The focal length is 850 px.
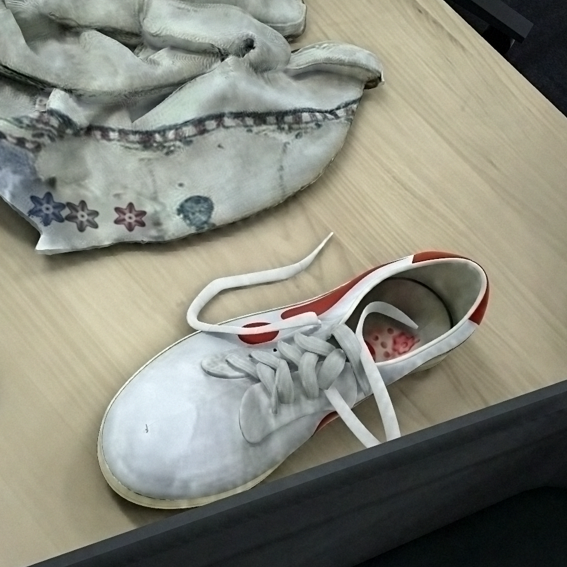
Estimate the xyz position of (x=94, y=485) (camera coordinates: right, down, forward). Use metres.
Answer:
(-0.100, 0.107, 0.447)

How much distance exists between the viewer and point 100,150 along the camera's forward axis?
0.54m

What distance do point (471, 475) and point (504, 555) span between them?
0.110 feet

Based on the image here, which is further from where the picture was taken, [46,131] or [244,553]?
[46,131]

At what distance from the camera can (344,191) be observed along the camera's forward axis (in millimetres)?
579

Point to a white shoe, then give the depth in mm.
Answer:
(287, 274), 534 mm

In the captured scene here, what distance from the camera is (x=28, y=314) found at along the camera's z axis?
1.576 ft

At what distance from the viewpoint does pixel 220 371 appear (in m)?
0.45

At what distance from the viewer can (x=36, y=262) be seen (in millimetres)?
496

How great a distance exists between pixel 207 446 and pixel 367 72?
0.30 metres

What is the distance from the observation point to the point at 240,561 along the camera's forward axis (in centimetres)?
17.3

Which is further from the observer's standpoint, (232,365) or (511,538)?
(232,365)

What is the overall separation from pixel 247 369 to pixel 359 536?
251mm

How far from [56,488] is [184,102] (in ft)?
0.82

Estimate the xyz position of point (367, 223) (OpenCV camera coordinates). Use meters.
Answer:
(0.056, -0.040, 0.571)

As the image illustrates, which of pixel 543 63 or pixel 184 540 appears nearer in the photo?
pixel 184 540

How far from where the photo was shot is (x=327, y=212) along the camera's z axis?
0.57m

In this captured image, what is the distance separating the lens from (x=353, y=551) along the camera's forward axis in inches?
7.73
